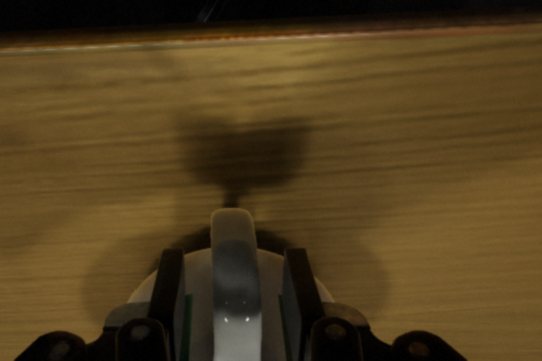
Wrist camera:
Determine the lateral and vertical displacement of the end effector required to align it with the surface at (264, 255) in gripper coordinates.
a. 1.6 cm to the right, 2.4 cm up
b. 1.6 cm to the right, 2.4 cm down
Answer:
b
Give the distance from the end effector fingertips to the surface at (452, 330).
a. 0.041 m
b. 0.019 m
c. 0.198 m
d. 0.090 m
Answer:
c
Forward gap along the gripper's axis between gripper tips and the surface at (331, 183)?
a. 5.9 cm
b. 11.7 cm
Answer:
a
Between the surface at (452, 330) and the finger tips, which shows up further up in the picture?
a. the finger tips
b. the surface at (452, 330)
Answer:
a
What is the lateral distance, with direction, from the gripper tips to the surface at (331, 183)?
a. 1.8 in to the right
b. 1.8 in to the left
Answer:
a
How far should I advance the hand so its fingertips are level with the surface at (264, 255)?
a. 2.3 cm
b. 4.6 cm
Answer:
b
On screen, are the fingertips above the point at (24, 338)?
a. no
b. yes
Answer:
b
